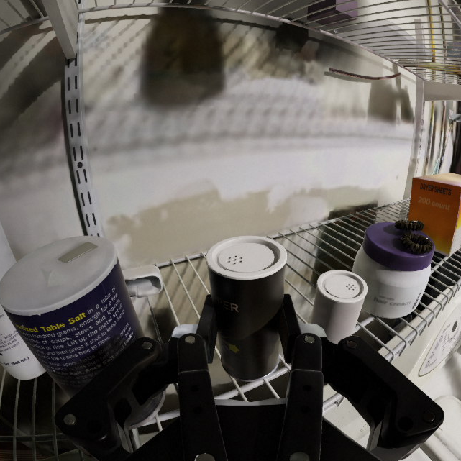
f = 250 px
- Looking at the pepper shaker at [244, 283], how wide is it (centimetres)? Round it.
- about 4 centimetres
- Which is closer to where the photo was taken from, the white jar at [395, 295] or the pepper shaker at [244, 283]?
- the pepper shaker
